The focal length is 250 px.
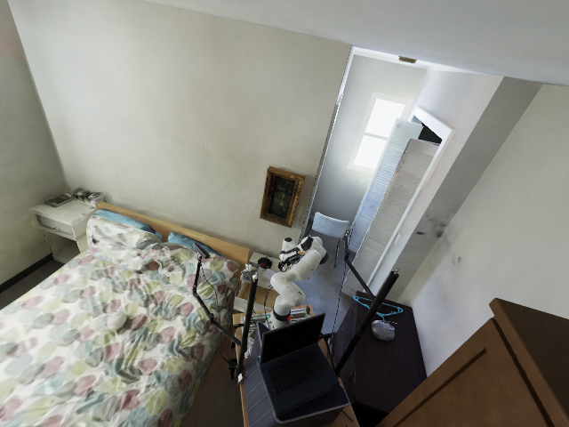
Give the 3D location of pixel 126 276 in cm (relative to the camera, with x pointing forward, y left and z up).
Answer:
(228.2, 144.8, -57.5)

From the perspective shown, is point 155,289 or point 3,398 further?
point 155,289

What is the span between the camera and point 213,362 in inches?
87.34

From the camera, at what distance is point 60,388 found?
1540 millimetres

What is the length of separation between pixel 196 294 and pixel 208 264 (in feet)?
2.415

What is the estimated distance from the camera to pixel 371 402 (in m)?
1.472

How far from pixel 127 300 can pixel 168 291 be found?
315 millimetres

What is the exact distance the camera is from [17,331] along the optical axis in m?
1.738

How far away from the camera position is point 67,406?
147.5 cm

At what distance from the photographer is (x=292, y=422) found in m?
1.182

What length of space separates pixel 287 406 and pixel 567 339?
3.442ft

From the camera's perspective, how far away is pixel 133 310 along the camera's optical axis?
6.726 ft

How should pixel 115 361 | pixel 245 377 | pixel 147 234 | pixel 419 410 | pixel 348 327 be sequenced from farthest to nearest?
pixel 147 234 > pixel 348 327 > pixel 115 361 > pixel 245 377 > pixel 419 410

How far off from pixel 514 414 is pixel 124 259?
265.0cm

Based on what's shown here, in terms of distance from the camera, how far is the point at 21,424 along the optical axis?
4.506 ft

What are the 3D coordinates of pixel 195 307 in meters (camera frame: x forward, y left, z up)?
(2.170, 0.780, -0.818)

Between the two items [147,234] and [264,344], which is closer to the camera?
[264,344]
